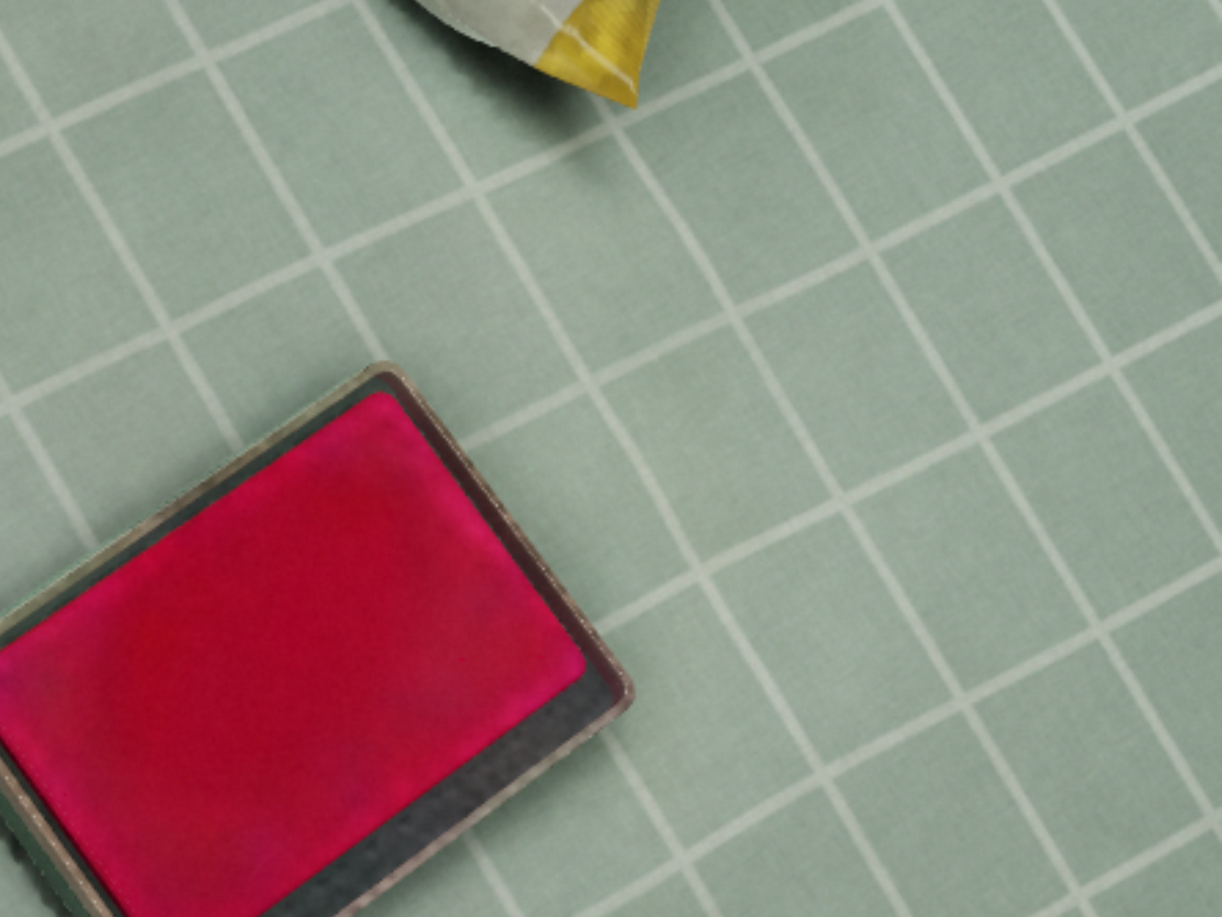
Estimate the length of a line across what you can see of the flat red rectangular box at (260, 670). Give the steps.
True span ≈ 8.4 cm
Edge pixels: (146, 512), (407, 873)
Span in the image = sqrt((407 - 146)^2 + (873 - 512)^2) = 445 px
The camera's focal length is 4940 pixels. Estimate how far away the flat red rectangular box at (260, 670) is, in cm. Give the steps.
Depth = focal length * true span / span in the image = 4940 * 8.4 / 445 = 93.2 cm
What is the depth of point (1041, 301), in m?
1.043
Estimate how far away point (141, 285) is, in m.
0.968
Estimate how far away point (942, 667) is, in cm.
100.5
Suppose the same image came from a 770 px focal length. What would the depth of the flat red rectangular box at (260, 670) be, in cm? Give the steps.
Depth = focal length * true span / span in the image = 770 * 8.4 / 445 = 14.5 cm
